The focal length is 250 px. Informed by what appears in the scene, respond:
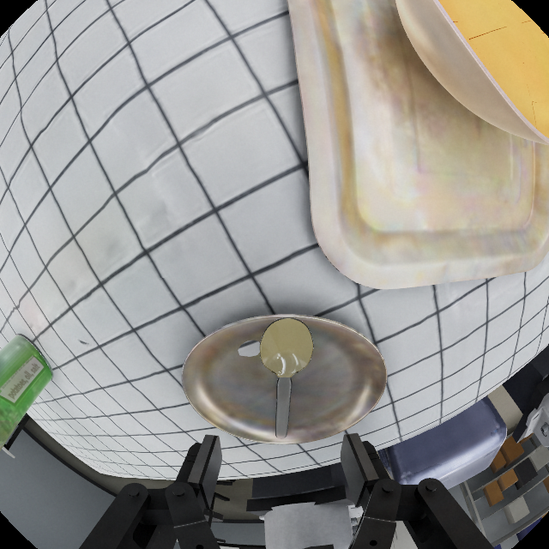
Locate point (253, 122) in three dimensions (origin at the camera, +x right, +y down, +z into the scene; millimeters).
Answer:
(-9, -69, 98)

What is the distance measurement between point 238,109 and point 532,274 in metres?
0.240

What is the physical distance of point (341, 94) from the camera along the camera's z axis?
8.7cm

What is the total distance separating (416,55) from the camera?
7.7 centimetres

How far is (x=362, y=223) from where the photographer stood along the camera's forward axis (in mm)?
114

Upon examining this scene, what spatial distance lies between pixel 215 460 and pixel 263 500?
33.8 cm

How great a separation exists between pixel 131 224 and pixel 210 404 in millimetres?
140

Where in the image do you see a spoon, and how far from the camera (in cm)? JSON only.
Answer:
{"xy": [284, 357], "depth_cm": 14.9}

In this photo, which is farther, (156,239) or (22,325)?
(22,325)

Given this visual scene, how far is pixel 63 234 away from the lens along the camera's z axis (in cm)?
12.3

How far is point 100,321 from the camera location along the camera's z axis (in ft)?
0.489

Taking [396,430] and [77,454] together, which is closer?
[396,430]

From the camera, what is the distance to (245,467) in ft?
0.741

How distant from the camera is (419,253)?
0.110 meters

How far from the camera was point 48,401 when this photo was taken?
0.215 metres

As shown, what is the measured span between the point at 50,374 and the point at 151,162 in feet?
0.838

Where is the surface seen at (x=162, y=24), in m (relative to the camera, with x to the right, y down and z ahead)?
(-0.059, -0.131, 0.074)

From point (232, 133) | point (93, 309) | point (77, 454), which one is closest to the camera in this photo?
point (232, 133)
